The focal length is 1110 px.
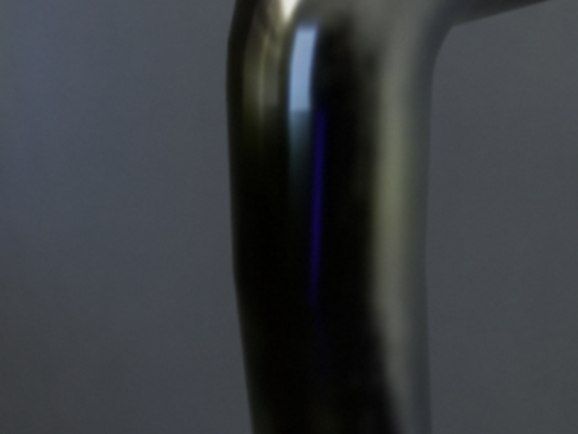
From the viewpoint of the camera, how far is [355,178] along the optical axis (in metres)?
0.096

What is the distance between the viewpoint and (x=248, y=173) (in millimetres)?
99

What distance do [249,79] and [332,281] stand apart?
0.020 metres

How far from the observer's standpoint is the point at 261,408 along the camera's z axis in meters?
0.110

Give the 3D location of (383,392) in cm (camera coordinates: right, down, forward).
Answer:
(0.9, 1.7, 10.6)

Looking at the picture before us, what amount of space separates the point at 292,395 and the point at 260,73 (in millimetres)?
32

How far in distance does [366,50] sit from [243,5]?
0.039 ft

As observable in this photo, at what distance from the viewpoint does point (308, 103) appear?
0.093m

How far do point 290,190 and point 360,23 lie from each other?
16 millimetres

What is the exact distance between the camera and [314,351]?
10.3 centimetres

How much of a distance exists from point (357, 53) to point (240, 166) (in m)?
0.016

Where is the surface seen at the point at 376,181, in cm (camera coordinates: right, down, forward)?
(0.8, -0.3, 9.6)

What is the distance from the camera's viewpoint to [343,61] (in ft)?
0.300

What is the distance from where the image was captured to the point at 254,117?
0.315 feet

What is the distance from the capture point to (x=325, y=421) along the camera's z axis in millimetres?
106

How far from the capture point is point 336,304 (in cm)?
10.1

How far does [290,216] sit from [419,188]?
0.041ft

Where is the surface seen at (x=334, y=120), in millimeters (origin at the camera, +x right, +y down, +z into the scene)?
(4, -8, 93)
